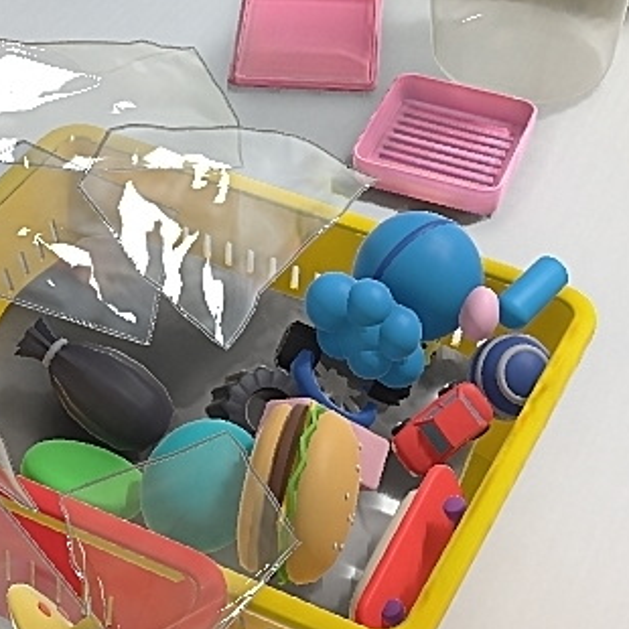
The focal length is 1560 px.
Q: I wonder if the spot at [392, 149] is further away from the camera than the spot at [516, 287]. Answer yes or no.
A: yes
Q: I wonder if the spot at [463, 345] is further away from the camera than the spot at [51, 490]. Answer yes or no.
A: yes
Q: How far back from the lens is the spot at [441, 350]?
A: 37.6 centimeters
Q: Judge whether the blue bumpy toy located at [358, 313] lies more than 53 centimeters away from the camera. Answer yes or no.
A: no
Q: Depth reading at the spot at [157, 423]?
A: 35.1 centimeters
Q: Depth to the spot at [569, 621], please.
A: 37.1 centimeters
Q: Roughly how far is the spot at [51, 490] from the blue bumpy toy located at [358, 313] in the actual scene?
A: 7.7 centimeters
